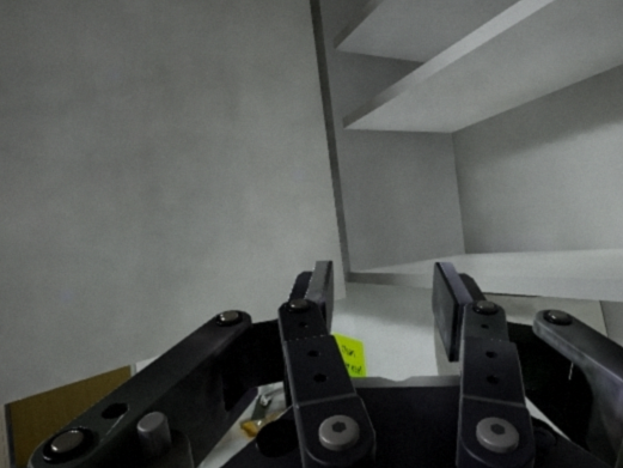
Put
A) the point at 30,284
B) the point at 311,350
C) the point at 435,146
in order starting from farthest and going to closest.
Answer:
the point at 435,146 > the point at 30,284 > the point at 311,350

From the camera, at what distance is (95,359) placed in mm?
403

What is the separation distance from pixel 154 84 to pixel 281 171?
0.20 m

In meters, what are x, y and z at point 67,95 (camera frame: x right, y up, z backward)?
(-0.218, 0.125, -0.414)

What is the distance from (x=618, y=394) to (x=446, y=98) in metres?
0.58

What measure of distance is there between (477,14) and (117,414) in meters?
0.72

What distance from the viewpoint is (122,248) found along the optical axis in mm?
434

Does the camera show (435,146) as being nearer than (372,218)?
No

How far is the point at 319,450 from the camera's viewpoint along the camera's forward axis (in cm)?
6.6

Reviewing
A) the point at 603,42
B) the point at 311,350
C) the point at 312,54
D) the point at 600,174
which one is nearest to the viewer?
the point at 311,350

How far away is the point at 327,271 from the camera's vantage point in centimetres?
15.3

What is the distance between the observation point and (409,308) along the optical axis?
3.284ft

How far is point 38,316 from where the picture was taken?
37.6 centimetres

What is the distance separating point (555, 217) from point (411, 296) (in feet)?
1.41

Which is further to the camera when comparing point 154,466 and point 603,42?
point 603,42

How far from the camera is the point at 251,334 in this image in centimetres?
12.2

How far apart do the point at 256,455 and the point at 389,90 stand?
0.58 metres

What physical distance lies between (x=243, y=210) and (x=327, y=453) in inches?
19.73

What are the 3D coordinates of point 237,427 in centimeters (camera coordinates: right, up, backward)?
(-28.3, -76.3, -169.7)

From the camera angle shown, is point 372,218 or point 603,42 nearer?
point 603,42

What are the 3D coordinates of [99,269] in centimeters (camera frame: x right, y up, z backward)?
(-19.2, -3.3, -41.6)

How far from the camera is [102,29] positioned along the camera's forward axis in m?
0.45

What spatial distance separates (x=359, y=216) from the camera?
2.369 feet
